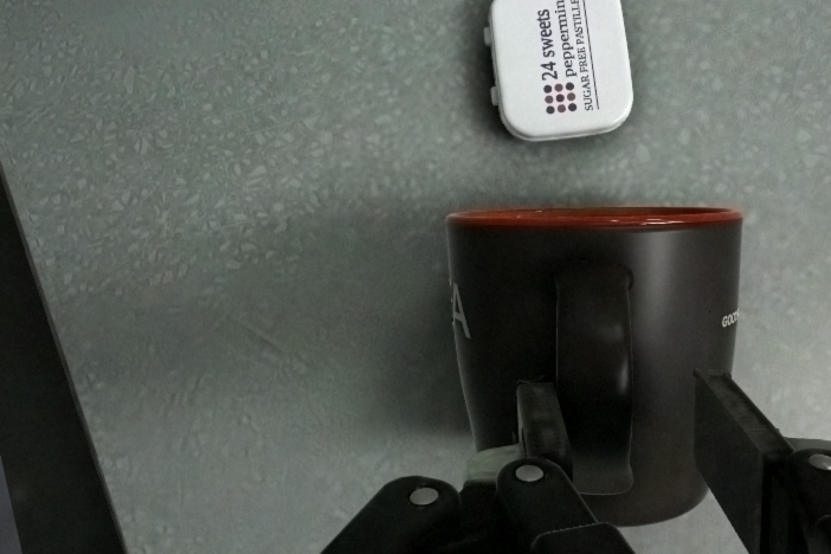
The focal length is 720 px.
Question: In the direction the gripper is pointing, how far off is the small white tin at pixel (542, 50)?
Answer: 0.115 metres

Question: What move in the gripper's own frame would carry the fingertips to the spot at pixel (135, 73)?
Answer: Left: 0.168 metres, then up: 0.081 metres, then forward: 0.131 metres

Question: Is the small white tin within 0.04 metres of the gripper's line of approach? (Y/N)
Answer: N

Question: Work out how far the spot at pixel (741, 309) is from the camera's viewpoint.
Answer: 0.266 metres

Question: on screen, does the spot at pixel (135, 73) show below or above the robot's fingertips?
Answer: Above

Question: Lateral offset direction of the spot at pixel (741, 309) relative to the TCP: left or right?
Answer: Right

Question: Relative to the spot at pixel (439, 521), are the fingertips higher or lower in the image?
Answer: Higher

